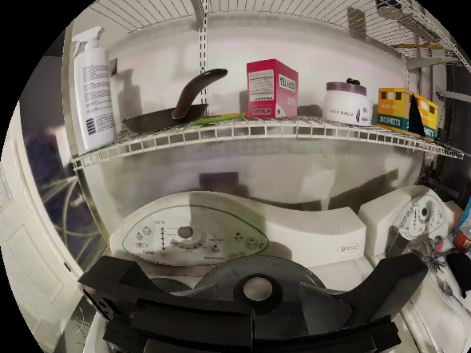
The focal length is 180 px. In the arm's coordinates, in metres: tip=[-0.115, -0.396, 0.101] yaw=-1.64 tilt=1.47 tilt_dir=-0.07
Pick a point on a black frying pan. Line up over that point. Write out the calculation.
Black frying pan: pixel (206, 77)
Spot straight below the gripper: (258, 297)
Error right in the image: about -0.050 m
Error up in the image: about 0.099 m
Image right, in the arm's axes = (cos(yaw), sin(yaw)) = (cos(-1.64), sin(-1.64)) = (-0.069, -0.998)
Image up, in the arm's axes = (-sin(yaw), cos(yaw)) = (0.998, -0.069)
Move = error right * image right + error up * image up = -0.050 * (-0.069, -0.998) + 0.099 * (0.998, -0.069) = (0.102, 0.043) m
New position = tip + move = (-0.115, -0.396) + (0.102, 0.043) = (-0.013, -0.353) m
Length of the move = sqrt(0.102^2 + 0.043^2) = 0.111 m
Lined up before moving (within 0.02 m)? 0.111 >= 0.02, so no
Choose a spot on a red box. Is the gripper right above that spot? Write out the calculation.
Red box: pixel (270, 80)
Spot straight below the gripper: (258, 297)
Error right in the image: about 0.029 m
Error up in the image: about 0.283 m
Image right, in the arm's axes = (cos(yaw), sin(yaw)) = (cos(-1.64), sin(-1.64)) = (-0.069, -0.998)
Image up, in the arm's axes = (-sin(yaw), cos(yaw)) = (0.998, -0.069)
Move = error right * image right + error up * image up = 0.029 * (-0.069, -0.998) + 0.283 * (0.998, -0.069) = (0.280, -0.048) m
New position = tip + move = (-0.115, -0.396) + (0.280, -0.048) = (0.165, -0.444) m
Length of the move = sqrt(0.280^2 + (-0.048)^2) = 0.284 m
Lined up (within 0.02 m)? 0.284 >= 0.02, so no
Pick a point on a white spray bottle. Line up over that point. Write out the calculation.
White spray bottle: pixel (97, 105)
Spot straight below the gripper: (258, 297)
Error right in the image: about -0.291 m
Error up in the image: about 0.174 m
Image right, in the arm's axes = (cos(yaw), sin(yaw)) = (cos(-1.64), sin(-1.64)) = (-0.069, -0.998)
Image up, in the arm's axes = (-sin(yaw), cos(yaw)) = (0.998, -0.069)
Move = error right * image right + error up * image up = -0.291 * (-0.069, -0.998) + 0.174 * (0.998, -0.069) = (0.194, 0.278) m
New position = tip + move = (-0.115, -0.396) + (0.194, 0.278) = (0.079, -0.118) m
Length of the move = sqrt(0.194^2 + 0.278^2) = 0.339 m
Lined up before moving (within 0.02 m)? 0.339 >= 0.02, so no
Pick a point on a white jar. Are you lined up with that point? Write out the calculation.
White jar: pixel (354, 103)
Spot straight below the gripper: (258, 297)
Error right in the image: about 0.187 m
Error up in the image: about 0.238 m
Image right, in the arm's axes = (cos(yaw), sin(yaw)) = (cos(-1.64), sin(-1.64)) = (-0.069, -0.998)
Image up, in the arm's axes = (-sin(yaw), cos(yaw)) = (0.998, -0.069)
Move = error right * image right + error up * image up = 0.187 * (-0.069, -0.998) + 0.238 * (0.998, -0.069) = (0.225, -0.203) m
New position = tip + move = (-0.115, -0.396) + (0.225, -0.203) = (0.110, -0.599) m
Length of the move = sqrt(0.225^2 + (-0.203)^2) = 0.303 m
Lined up (within 0.02 m)? 0.303 >= 0.02, so no
